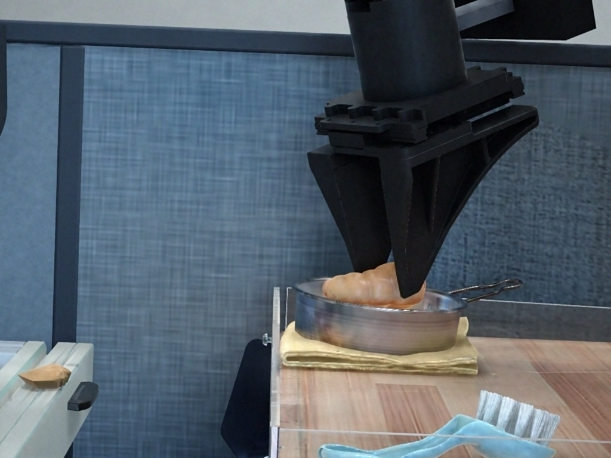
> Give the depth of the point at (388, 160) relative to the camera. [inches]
32.5 in.
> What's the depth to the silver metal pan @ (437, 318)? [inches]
33.6 in.
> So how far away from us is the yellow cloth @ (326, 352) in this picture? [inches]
33.0 in.
